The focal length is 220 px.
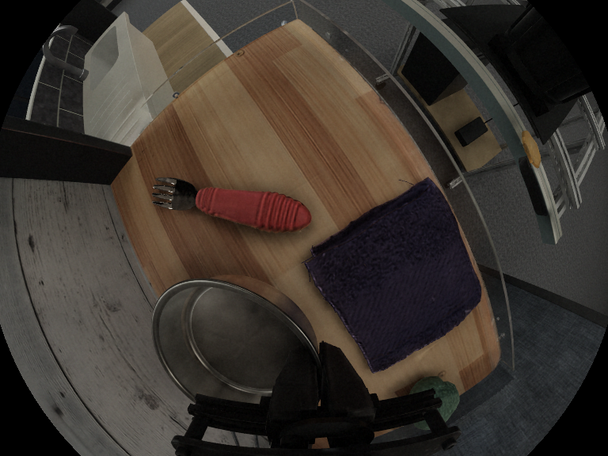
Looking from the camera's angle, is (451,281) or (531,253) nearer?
(451,281)

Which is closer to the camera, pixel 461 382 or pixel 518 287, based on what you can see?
pixel 461 382

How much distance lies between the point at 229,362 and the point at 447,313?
160 mm

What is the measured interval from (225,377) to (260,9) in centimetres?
136.0

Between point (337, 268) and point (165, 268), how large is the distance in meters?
0.146

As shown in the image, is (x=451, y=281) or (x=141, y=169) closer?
(x=451, y=281)

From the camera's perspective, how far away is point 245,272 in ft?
0.506

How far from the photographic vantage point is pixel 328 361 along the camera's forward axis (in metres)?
0.084

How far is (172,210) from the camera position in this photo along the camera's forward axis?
159mm

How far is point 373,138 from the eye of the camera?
13.7 cm

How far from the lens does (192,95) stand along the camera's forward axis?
5.94 inches

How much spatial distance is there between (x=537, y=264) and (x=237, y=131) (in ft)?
4.308

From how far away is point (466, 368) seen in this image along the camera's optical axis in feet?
0.451

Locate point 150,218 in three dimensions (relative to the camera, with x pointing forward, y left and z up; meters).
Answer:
(0.163, 0.137, 0.008)

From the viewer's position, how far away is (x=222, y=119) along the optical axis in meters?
0.149

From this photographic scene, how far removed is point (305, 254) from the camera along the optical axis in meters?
0.148

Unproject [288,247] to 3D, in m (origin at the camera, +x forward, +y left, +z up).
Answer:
(0.149, 0.011, -0.013)

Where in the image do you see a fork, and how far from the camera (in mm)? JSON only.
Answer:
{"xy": [287, 211], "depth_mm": 134}
